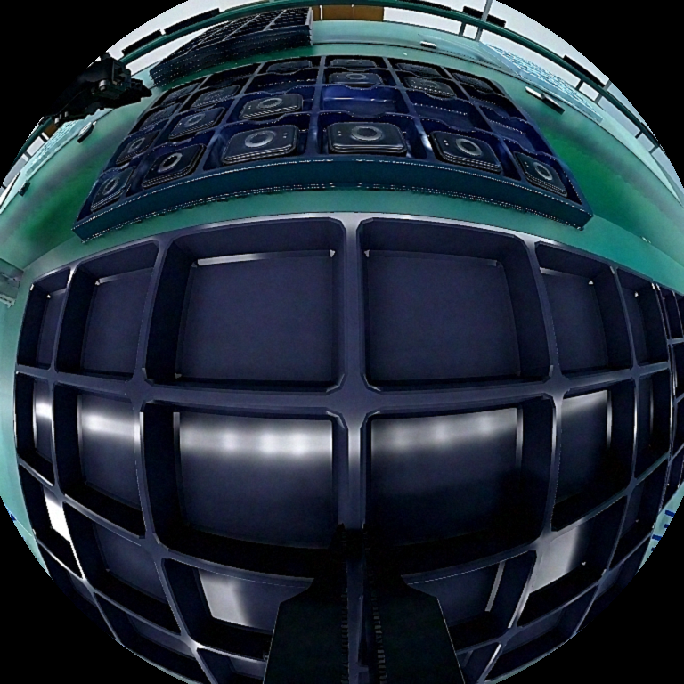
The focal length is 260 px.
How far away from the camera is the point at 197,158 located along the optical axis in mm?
129

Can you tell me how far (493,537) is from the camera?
0.065 meters

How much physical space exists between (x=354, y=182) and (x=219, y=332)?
11.7cm

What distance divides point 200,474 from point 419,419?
0.272 feet

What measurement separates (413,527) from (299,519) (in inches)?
1.62

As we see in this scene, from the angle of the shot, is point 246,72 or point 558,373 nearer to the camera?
point 558,373

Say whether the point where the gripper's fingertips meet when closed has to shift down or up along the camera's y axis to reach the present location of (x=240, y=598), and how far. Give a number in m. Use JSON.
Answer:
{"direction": "down", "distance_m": 0.052}

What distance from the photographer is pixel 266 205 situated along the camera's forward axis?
13.8 centimetres

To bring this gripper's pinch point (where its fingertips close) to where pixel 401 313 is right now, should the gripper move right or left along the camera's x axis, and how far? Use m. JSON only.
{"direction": "right", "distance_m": 0.018}

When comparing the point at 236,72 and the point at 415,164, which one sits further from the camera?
the point at 236,72

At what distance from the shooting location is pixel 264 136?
12.7 cm

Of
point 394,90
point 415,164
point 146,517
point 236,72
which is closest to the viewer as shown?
point 146,517

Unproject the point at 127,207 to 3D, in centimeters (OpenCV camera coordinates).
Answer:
(-15.5, -9.7, 12.4)

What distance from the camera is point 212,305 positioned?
9.2cm

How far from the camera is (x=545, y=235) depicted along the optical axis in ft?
0.451

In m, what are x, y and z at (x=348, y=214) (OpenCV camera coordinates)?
(0.002, -0.043, 0.080)

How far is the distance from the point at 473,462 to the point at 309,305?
84 millimetres

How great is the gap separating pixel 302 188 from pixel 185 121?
157 mm

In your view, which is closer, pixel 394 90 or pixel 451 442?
pixel 451 442

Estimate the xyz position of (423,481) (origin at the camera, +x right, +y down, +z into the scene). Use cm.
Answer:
(2.8, 4.9, 7.8)

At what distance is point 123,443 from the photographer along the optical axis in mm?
79

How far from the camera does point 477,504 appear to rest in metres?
0.075

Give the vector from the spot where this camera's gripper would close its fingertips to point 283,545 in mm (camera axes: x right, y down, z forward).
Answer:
(-24, 16, 4)

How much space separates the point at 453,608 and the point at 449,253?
159mm

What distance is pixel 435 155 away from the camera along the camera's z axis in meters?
0.133

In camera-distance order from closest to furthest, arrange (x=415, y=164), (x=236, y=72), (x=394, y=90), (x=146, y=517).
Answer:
(x=146, y=517) → (x=415, y=164) → (x=394, y=90) → (x=236, y=72)

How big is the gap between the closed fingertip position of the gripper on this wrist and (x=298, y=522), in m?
0.021
